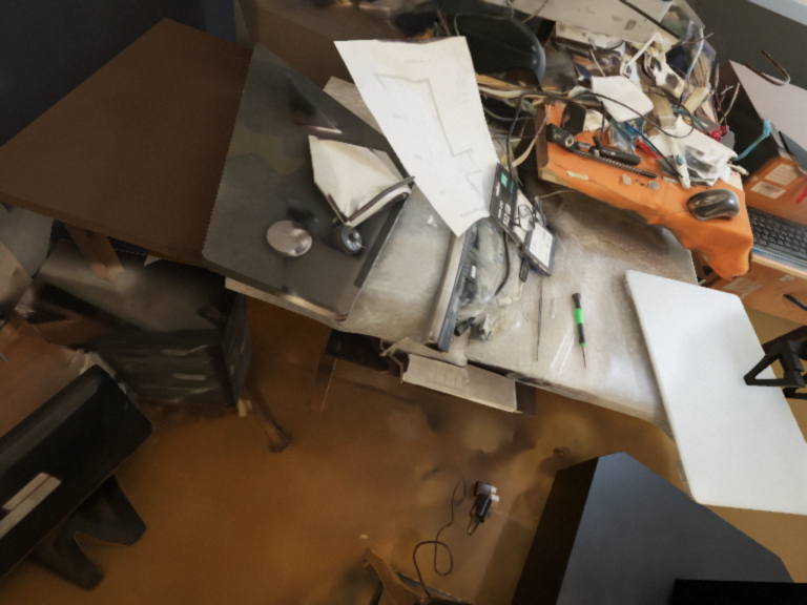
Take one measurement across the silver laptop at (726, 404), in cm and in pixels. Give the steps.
Real size ≈ 37.4 cm
Edges: (692, 284), (757, 510)
Size in pixels = sqrt((757 - 692)^2 + (510 - 284)^2) = 235 px
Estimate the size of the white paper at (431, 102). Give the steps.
Real size ≈ 30.9 cm
Edges: (399, 39), (489, 216)
Size in pixels = sqrt((489 - 399)^2 + (216 - 39)^2) = 199 px
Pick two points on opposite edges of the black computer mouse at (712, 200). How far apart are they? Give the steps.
Real size ≈ 5.4 cm
Edges: (712, 189), (713, 219)
Size in pixels = sqrt((713 - 712)^2 + (219 - 189)^2) = 30 px
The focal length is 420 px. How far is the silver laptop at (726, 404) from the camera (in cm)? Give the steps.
Depth = focal length * real size / size in pixels = 420 * 37.4 / 235 = 66.8 cm
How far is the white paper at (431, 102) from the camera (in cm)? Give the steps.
Depth = focal length * real size / size in pixels = 420 * 30.9 / 199 = 65.2 cm
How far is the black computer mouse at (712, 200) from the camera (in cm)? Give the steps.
Depth = focal length * real size / size in pixels = 420 * 5.4 / 30 = 75.6 cm
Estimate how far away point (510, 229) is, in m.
0.69
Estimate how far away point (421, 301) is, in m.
0.57
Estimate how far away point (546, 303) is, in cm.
68.2
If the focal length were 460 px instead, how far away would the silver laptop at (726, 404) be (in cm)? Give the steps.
Depth = focal length * real size / size in pixels = 460 * 37.4 / 235 = 73.2 cm
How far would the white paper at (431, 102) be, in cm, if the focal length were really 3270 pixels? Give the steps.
Depth = focal length * real size / size in pixels = 3270 * 30.9 / 199 = 507.8 cm
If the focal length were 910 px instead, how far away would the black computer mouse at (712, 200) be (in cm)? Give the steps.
Depth = focal length * real size / size in pixels = 910 * 5.4 / 30 = 163.8 cm
